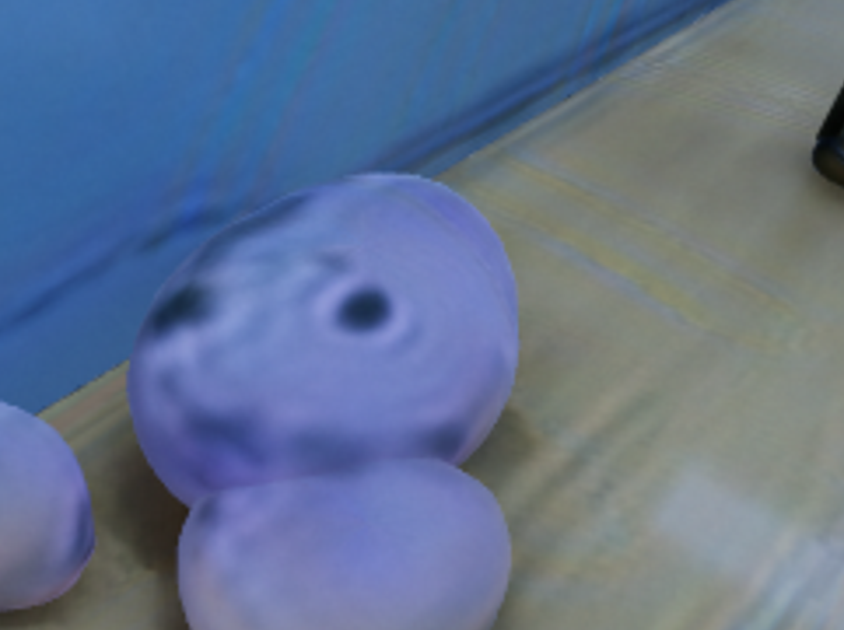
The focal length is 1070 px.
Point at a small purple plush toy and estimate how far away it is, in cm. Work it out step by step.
Location: (281, 330)
Opposite edges: (140, 444), (483, 444)
Size in the image = 483 - 140 = 343 px
Physical size ≈ 4.4 cm
Depth = focal length · physical size / size in the image = 1070 · 4.4 / 343 = 13.7 cm
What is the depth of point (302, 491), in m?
0.12
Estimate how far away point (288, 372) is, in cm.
12.7
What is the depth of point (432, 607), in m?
0.12
